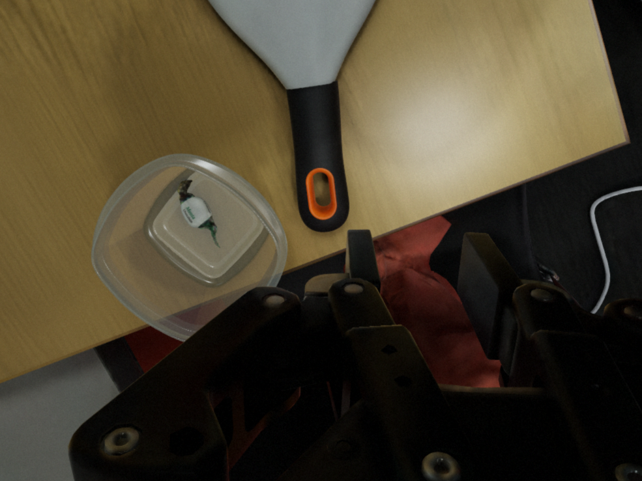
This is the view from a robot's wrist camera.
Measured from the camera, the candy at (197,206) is 39.5cm away.
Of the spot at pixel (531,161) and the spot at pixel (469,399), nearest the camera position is the spot at pixel (469,399).
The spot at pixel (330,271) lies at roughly 73.0cm from the camera.
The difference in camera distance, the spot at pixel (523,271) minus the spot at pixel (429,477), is 61.7cm.
